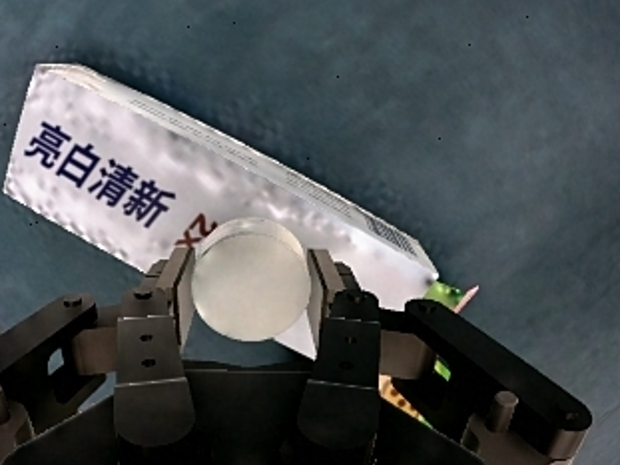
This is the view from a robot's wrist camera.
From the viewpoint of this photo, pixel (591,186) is 22 cm away.
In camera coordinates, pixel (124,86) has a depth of 19 cm.
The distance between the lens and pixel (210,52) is 19 cm.
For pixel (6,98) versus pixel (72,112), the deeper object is pixel (6,98).
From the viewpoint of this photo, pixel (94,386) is 10 cm away.
